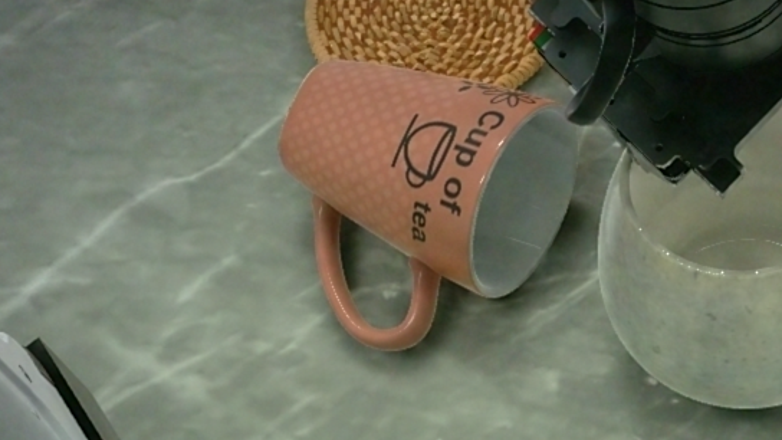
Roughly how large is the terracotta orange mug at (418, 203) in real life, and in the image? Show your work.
Actual size ≈ 9.5 cm
Edges: (393, 350), (441, 74)
Size in the image = sqrt((441 - 393)^2 + (350 - 74)^2) = 280 px
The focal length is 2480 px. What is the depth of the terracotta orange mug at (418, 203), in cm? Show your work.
Depth = focal length * actual size / size in the image = 2480 * 9.5 / 280 = 84.1 cm
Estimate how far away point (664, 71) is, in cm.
71.3
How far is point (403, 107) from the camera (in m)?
0.835
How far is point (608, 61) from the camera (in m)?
0.602
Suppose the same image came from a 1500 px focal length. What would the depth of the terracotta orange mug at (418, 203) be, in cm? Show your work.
Depth = focal length * actual size / size in the image = 1500 * 9.5 / 280 = 50.9 cm
